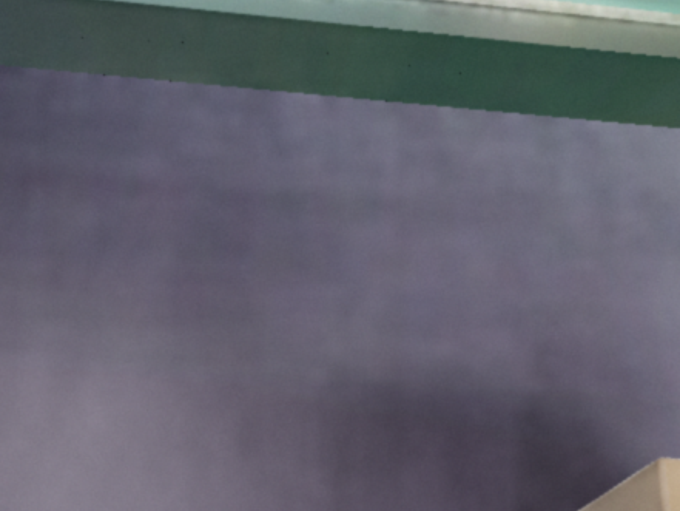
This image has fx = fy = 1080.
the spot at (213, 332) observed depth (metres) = 0.938
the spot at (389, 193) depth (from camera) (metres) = 1.026
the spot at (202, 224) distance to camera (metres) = 0.982
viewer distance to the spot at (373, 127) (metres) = 1.057
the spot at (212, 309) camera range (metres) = 0.947
